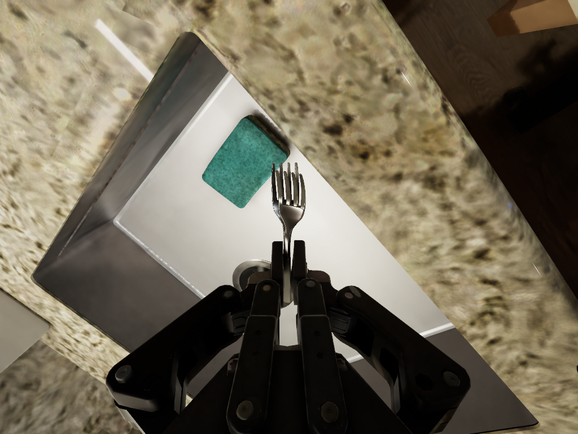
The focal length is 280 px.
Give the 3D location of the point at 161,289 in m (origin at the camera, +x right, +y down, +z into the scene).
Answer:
(-0.219, 0.124, 0.475)

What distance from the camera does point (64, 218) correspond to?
0.28 metres

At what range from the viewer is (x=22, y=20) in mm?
194

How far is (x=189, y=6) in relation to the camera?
167mm

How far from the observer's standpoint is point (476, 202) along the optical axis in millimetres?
187

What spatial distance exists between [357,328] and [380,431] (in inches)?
2.21

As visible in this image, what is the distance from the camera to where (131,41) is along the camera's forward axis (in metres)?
0.18

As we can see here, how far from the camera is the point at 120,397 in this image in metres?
0.09

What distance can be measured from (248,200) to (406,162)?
0.23 meters

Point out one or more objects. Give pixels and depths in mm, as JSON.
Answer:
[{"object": "fork", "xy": [285, 212], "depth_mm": 157}, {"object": "sponge", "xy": [248, 141], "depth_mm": 333}]

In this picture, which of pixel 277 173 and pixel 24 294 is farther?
pixel 24 294

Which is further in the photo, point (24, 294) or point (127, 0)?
point (24, 294)

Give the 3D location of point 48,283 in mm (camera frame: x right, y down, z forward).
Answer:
(-319, 88, 366)

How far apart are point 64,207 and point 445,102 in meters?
0.34

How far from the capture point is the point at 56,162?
25.0 centimetres

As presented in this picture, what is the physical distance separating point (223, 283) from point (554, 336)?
0.43m

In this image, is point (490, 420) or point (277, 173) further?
point (490, 420)

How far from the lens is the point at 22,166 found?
0.26 metres
